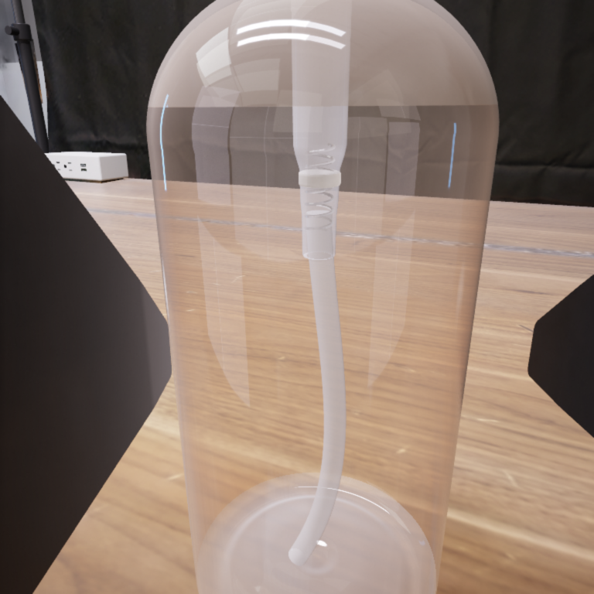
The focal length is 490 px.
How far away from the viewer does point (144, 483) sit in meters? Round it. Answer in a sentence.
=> The range from the camera to point (144, 483) is 0.18m.
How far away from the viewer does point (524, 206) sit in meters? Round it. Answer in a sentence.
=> The range from the camera to point (524, 206) is 0.67m.
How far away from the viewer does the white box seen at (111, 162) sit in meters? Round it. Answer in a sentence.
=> The range from the camera to the white box seen at (111, 162) is 0.91m.
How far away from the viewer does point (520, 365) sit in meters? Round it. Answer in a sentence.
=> The range from the camera to point (520, 365) is 0.26m.
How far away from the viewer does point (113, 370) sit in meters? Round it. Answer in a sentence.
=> The range from the camera to point (113, 370) is 0.07m.
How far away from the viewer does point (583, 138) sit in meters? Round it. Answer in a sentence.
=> The range from the camera to point (583, 138) is 0.65m.
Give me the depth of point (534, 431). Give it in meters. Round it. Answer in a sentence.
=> The distance between the lens and point (534, 431) is 0.21m.
